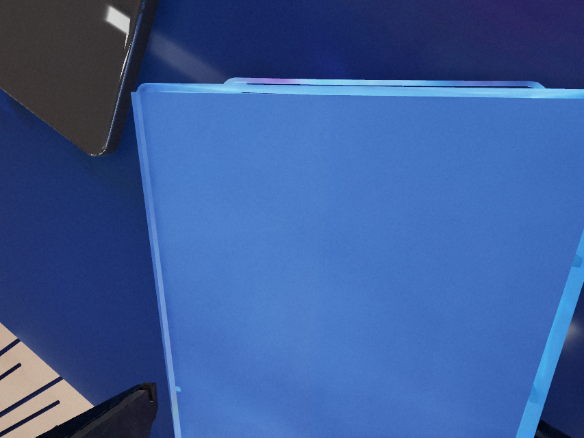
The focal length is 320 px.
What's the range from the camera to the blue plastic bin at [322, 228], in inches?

2.4 inches

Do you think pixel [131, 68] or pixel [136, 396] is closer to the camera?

Pixel [136, 396]

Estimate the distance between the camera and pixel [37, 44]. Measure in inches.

5.0 inches

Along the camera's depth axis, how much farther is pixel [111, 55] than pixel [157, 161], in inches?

1.7 inches

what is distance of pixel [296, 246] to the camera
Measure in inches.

2.5 inches

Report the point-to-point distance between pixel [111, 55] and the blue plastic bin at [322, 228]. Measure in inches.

4.2 inches

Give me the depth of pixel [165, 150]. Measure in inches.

2.8 inches

